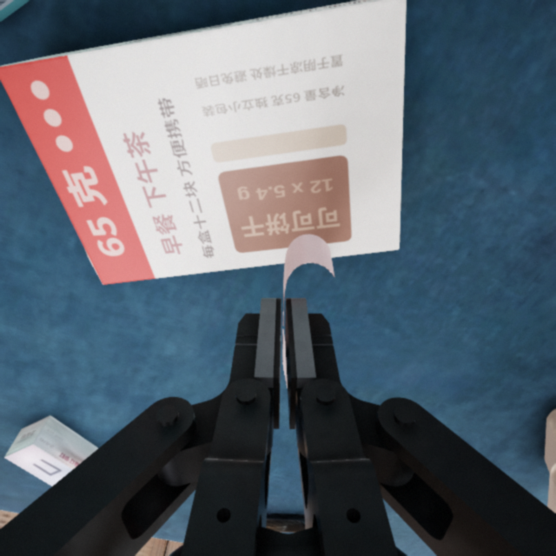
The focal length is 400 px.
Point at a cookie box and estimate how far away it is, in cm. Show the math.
Location: (182, 160)
Edge pixels: (42, 164), (403, 122)
Span in pixels = sqrt((403 - 42)^2 + (164 - 122)^2) = 363 px
Physical span ≈ 14.7 cm
Distance from the camera = focal length * physical span / span in pixels = 400 * 14.7 / 363 = 16.2 cm
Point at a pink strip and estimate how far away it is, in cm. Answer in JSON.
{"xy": [301, 250], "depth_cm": 13.1}
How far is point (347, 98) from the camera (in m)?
0.151
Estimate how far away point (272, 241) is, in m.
0.187
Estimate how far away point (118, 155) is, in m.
0.164
